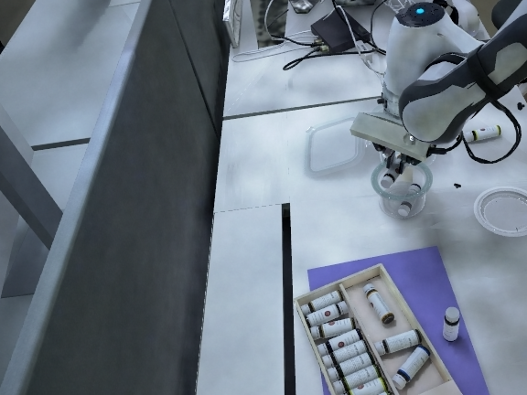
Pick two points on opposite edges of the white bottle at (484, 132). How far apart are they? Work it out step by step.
Real size ≈ 6.4 cm
Edge pixels: (473, 135), (500, 129)
Size in pixels = √((500 - 473)² + (135 - 129)²) = 28 px
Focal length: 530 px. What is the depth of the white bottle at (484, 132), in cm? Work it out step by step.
Depth = focal length · real size / size in pixels = 530 · 6.4 / 28 = 121.1 cm
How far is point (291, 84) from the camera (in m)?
1.49
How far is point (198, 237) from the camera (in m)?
1.15
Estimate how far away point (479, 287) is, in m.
0.97
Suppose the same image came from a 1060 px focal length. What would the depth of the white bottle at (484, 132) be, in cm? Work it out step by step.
Depth = focal length · real size / size in pixels = 1060 · 6.4 / 28 = 242.3 cm
